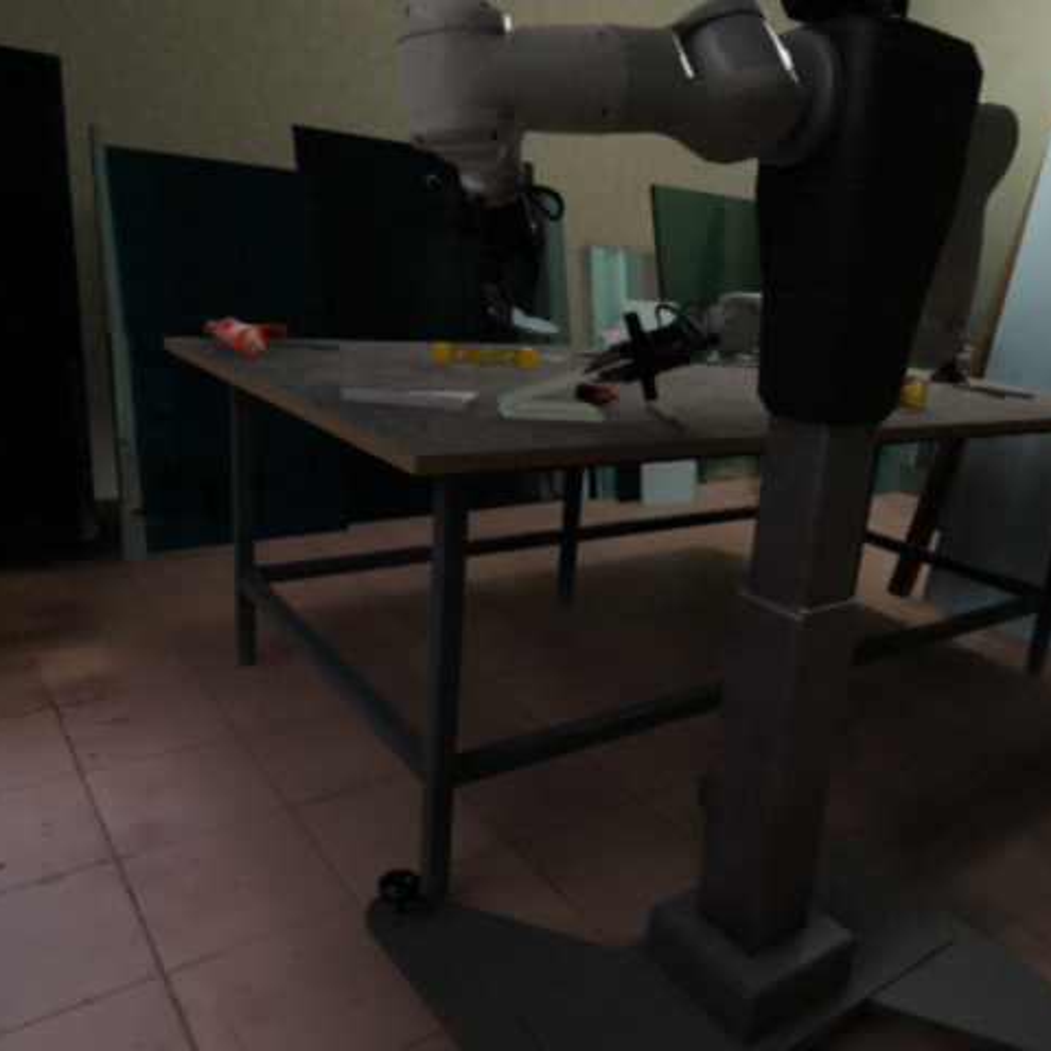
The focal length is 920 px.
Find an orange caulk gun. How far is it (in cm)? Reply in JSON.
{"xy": [248, 340], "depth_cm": 186.2}
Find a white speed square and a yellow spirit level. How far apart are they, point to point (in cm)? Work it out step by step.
White speed square: pixel (388, 397), depth ≈ 145.8 cm
Yellow spirit level: pixel (471, 355), depth ≈ 207.3 cm
Offset across the image ≈ 18.8 cm
Depth offset = 207.3 − 145.8 = 61.5 cm
Total distance = √(offset across the image² + depth offset²) = √(18.8² + 61.5²) = 64.3 cm
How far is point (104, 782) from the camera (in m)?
1.733
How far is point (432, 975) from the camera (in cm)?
127.0
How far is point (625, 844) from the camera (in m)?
1.689
